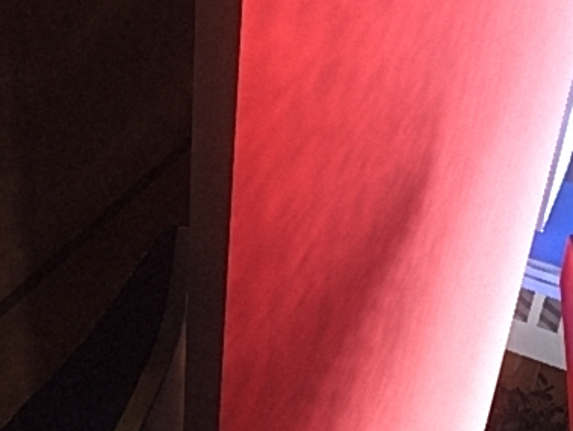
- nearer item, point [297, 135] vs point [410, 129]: point [297, 135]
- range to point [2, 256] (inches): 6.1
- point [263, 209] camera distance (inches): 2.3
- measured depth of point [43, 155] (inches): 6.1
